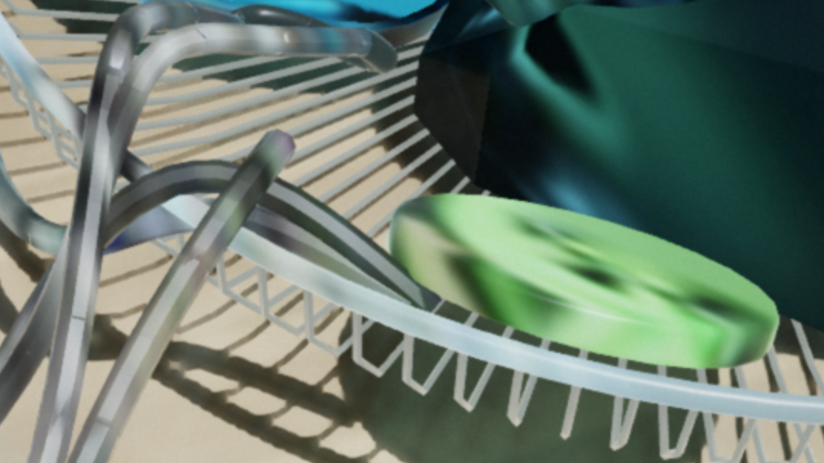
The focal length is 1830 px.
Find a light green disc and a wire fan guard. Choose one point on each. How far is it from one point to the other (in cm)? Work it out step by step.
Light green disc: pixel (637, 285), depth: about 30.3 cm
Wire fan guard: pixel (589, 379), depth: about 28.1 cm
Difference in the image plane: about 1.8 cm
Depth difference = 30.3 - 28.1 = 2.2 cm
Distance = sqrt(difference in the image plane^2 + depth difference^2) = sqrt(1.8^2 + 2.2^2) = 2.8 cm
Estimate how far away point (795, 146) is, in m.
0.314
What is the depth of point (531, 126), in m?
0.343
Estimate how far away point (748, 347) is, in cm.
29.4
